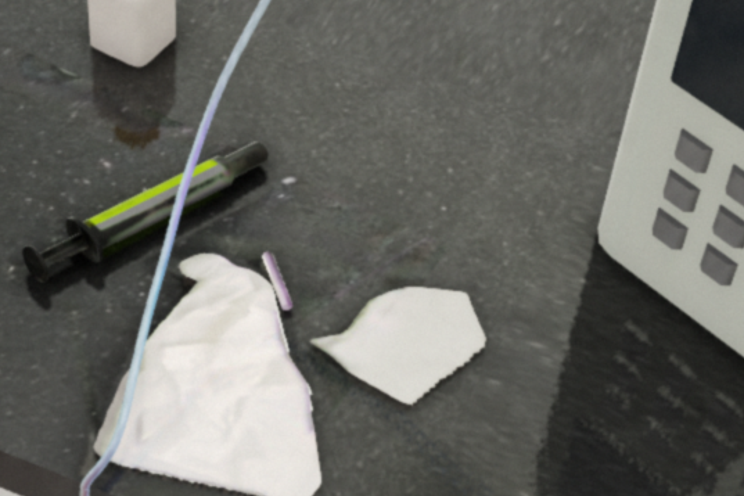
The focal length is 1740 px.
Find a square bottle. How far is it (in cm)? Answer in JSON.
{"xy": [148, 13], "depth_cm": 92.4}
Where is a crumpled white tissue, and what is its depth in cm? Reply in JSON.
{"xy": [187, 396], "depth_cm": 80.1}
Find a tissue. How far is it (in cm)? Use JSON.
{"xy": [399, 337], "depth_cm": 83.1}
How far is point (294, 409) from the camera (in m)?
0.801
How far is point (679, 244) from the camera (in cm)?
82.7
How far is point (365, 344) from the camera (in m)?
0.827
